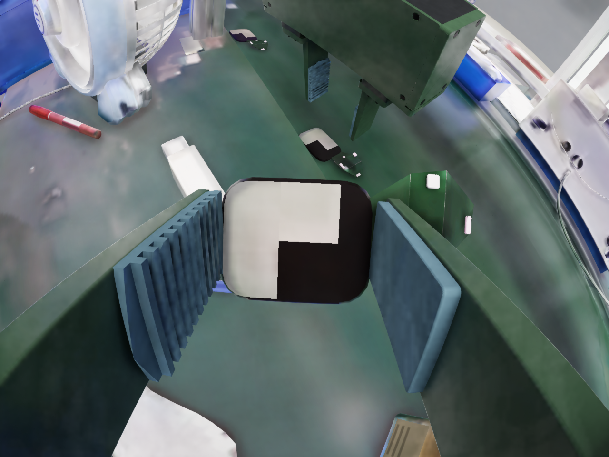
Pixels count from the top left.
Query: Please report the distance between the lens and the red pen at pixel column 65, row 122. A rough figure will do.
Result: 10 in or so.
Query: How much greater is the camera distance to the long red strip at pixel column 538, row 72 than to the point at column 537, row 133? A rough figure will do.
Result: It's 30 in farther away.
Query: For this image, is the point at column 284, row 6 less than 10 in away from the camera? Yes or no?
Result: Yes.
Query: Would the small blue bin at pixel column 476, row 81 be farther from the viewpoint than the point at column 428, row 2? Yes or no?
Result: Yes.
